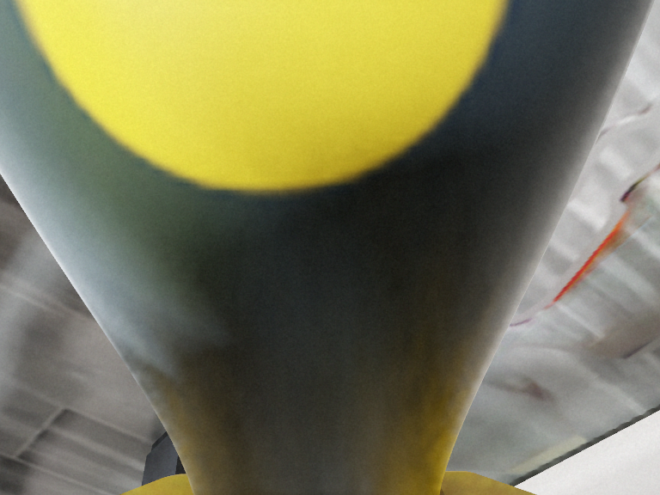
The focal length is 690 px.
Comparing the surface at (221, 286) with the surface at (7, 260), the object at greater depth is the surface at (7, 260).
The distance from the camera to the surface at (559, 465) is 42.6cm.
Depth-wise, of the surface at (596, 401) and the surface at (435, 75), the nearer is the surface at (435, 75).
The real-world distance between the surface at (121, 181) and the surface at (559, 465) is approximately 44.4cm.
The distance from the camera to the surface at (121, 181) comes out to 2.9cm.
